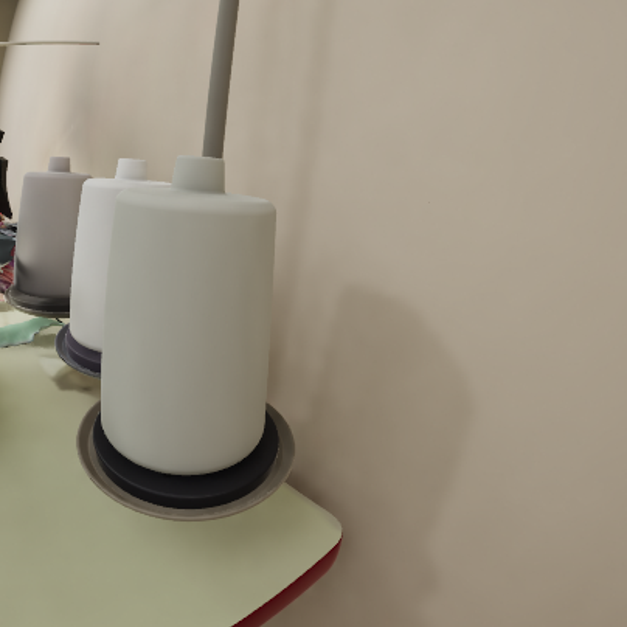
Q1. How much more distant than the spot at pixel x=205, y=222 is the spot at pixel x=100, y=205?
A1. Depth difference is 10.0 cm.

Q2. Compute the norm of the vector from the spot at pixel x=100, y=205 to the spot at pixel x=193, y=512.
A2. 23.3 cm

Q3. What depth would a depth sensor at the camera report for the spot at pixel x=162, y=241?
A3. The spot at pixel x=162, y=241 sits about 14.9 cm away.

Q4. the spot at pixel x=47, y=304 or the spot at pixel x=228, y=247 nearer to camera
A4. The spot at pixel x=228, y=247.

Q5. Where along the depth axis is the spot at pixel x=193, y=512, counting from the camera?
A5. Depth: 17.7 cm.

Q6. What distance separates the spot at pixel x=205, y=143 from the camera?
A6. Its depth is about 24.2 cm.

